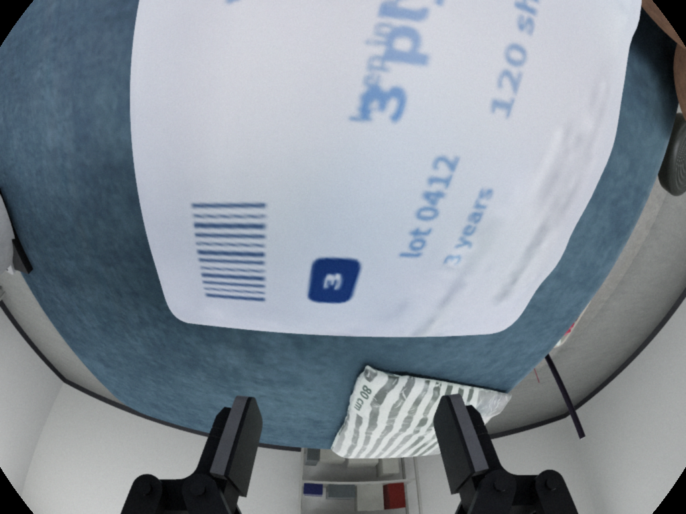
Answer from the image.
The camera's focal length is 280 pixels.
What's the range from the camera to the spot at pixel 426,274? Answer: Around 69 mm.
What's the depth of the spot at pixel 277,296 in this frame? Answer: Around 75 mm.
quick check: the spot at pixel 394,118 or the spot at pixel 90,169 closer to cam? Answer: The spot at pixel 394,118.
Say whether the spot at pixel 411,286 is located less than 30 mm from the camera that shot this. Return a boolean. Answer: False
I'd like the distance from the camera to the spot at pixel 312,278. Answer: Around 70 mm.
the depth at the spot at pixel 437,115? Answer: Around 45 mm.
The spot at pixel 312,278 from the spot at pixel 277,296, distance? Answer: Around 13 mm.
